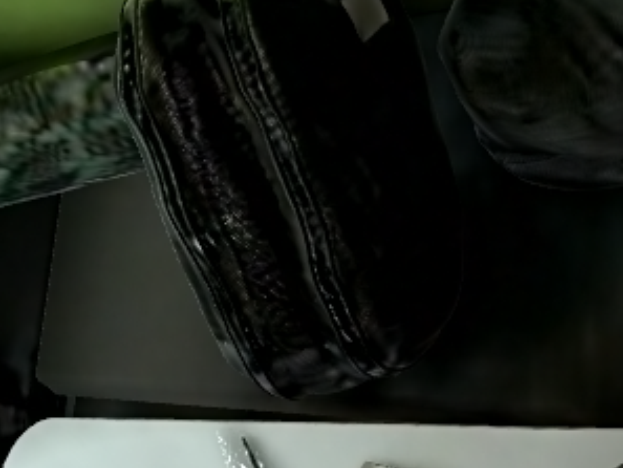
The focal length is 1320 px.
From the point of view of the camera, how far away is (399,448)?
142.5 centimetres

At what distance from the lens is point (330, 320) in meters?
1.532

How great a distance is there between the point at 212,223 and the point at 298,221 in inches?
4.55

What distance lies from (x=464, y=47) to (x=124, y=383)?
0.780m

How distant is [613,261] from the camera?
156.3cm

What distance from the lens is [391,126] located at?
1.502 meters

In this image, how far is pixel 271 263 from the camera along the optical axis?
1.546 m

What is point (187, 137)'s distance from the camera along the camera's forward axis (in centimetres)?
153.0

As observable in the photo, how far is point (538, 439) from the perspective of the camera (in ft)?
4.379

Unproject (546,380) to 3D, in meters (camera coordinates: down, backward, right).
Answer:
(0.171, -1.578, 0.273)

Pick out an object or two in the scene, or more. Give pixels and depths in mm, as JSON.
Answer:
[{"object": "black backpack", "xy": [261, 49], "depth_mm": 1457}]

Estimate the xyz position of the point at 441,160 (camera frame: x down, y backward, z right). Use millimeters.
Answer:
(-88, -1589, 154)

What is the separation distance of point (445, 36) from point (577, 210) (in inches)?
10.25

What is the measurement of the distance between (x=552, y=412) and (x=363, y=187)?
35.1 centimetres

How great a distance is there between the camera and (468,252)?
168.0cm
